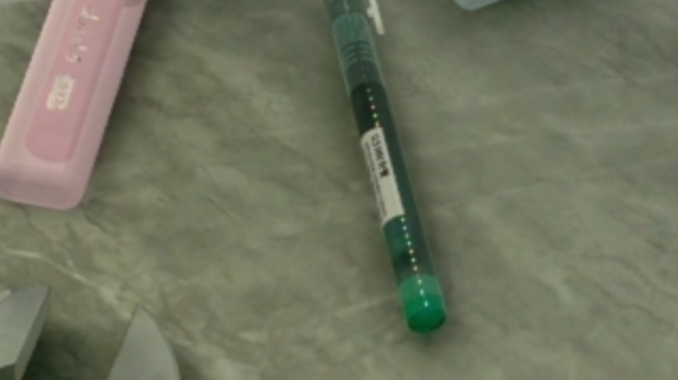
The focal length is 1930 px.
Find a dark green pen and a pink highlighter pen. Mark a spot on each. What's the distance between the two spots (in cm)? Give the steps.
Dark green pen: at (362, 71), depth ~ 50.9 cm
Pink highlighter pen: at (86, 15), depth ~ 51.0 cm
Offset across the image ~ 7.4 cm
Depth offset = 51.0 - 50.9 = 0.1 cm
Straight-line distance = sqrt(offset across the image**2 + depth offset**2) = sqrt(7.4**2 + 0.1**2) = 7.4 cm
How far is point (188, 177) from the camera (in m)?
0.494
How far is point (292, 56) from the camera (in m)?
0.528
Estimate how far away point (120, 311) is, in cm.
46.2
